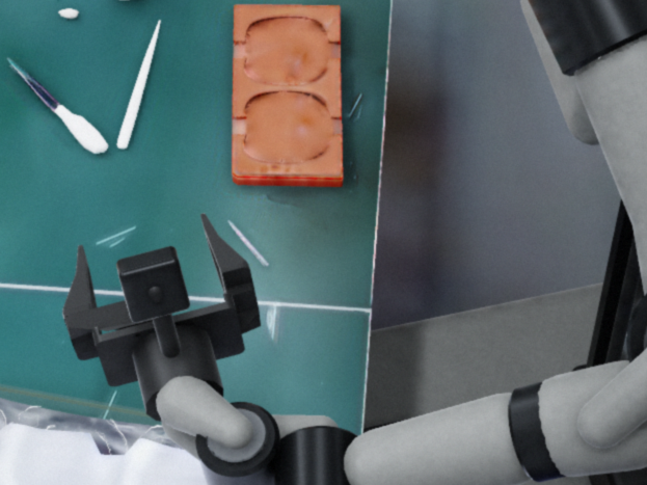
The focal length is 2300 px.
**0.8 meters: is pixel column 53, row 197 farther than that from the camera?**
Yes

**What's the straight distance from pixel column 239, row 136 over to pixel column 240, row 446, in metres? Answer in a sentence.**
Pixel column 239, row 136 and pixel column 240, row 446 sit about 0.49 meters from each other.

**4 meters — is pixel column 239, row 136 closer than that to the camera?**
Yes

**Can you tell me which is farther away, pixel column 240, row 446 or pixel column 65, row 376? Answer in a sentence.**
Between pixel column 240, row 446 and pixel column 65, row 376, the more distant from the lens is pixel column 65, row 376.

